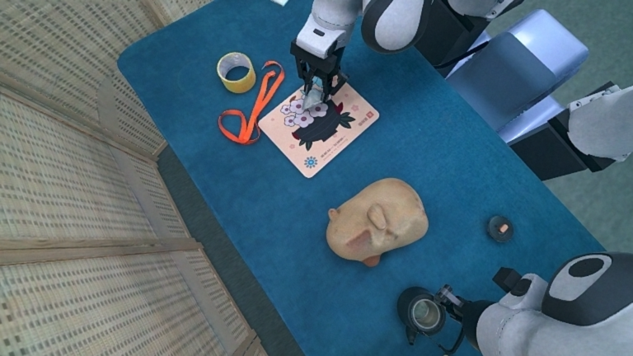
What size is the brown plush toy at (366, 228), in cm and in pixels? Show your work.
Actual size: about 21.1 cm
Edges: (332, 250), (418, 197)
Size in pixels = sqrt((418 - 332)^2 + (250 - 197)^2) = 101 px
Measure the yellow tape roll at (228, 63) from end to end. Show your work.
Actual size: about 8.8 cm
Edges: (221, 80), (252, 65)
Size in pixels = sqrt((252 - 221)^2 + (80 - 65)^2) = 34 px
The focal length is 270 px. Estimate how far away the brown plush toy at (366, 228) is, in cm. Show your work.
Depth = focal length * actual size / size in pixels = 270 * 21.1 / 101 = 56.4 cm
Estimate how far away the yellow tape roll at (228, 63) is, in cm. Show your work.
Depth = focal length * actual size / size in pixels = 270 * 8.8 / 34 = 69.9 cm
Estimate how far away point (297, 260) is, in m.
0.634
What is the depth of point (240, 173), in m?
0.682
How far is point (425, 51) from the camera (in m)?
0.966
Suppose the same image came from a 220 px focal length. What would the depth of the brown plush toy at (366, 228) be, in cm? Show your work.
Depth = focal length * actual size / size in pixels = 220 * 21.1 / 101 = 46.0 cm
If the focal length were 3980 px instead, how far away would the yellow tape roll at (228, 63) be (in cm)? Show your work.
Depth = focal length * actual size / size in pixels = 3980 * 8.8 / 34 = 1030.1 cm
